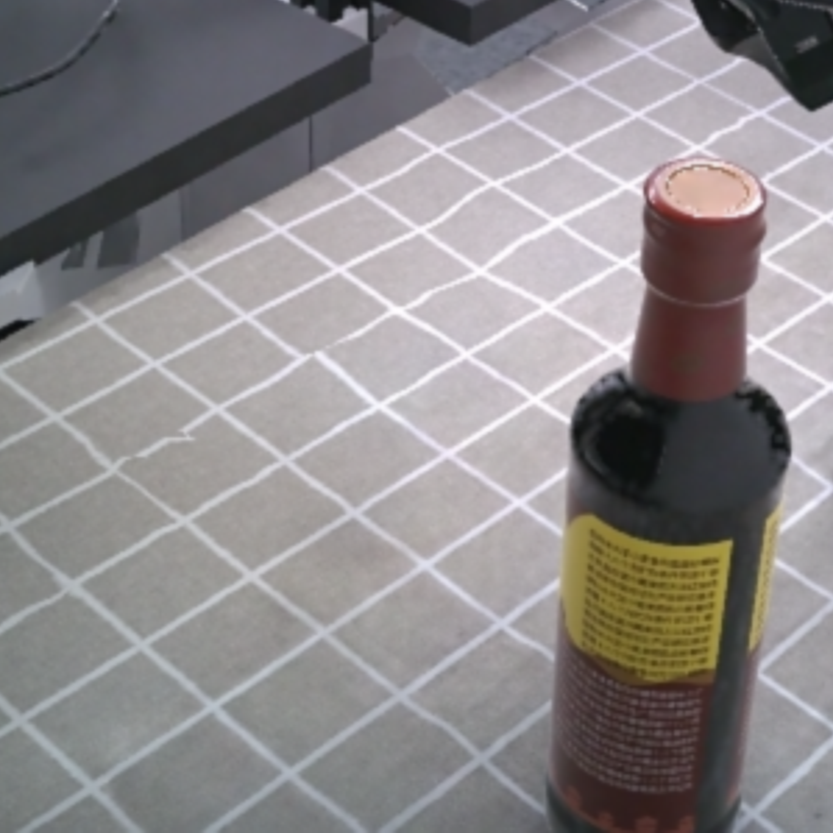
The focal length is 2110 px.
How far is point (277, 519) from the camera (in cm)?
77.9
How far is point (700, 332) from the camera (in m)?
0.554
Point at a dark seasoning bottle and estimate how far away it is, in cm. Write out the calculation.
Position in the image: (675, 683)
Opposite edges: (560, 554), (774, 569)
Size in the image = sqrt((774 - 560)**2 + (569 - 554)**2) = 215 px
True size ~ 6.1 cm
Distance = focal length * true size / size in the image = 2110 * 6.1 / 215 = 59.9 cm
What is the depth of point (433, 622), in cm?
74.3
